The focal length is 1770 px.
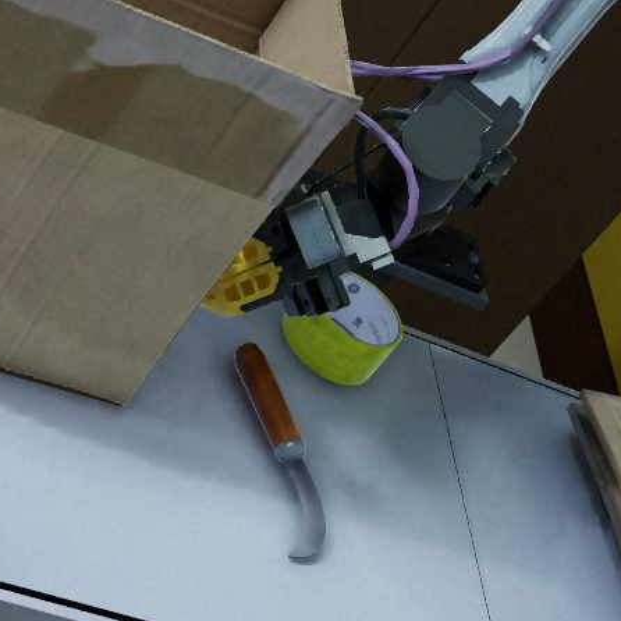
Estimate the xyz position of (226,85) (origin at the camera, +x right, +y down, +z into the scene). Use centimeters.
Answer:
(-5.0, -13.3, 104.6)

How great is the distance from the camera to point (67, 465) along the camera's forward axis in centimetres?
116.2

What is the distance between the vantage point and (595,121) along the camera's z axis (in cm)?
223.8

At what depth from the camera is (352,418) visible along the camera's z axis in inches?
53.93

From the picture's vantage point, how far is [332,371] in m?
1.380

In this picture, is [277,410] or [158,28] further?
[277,410]

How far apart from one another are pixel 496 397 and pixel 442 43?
755 mm

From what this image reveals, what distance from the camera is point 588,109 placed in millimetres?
2224

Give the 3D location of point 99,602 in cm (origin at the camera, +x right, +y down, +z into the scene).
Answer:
(-13.1, 18.1, 109.5)

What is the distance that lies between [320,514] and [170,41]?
0.391 m

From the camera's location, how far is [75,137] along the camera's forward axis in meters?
1.057

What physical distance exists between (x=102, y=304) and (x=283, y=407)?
196 millimetres

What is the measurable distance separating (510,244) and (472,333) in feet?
0.542

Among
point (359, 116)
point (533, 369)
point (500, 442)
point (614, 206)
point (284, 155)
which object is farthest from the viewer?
point (533, 369)

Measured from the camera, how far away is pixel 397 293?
241.1 centimetres

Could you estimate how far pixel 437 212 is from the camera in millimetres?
1272

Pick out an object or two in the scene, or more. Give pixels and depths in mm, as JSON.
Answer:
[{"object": "curved knife", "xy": [269, 390], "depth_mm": 1298}]

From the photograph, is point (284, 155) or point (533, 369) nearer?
point (284, 155)
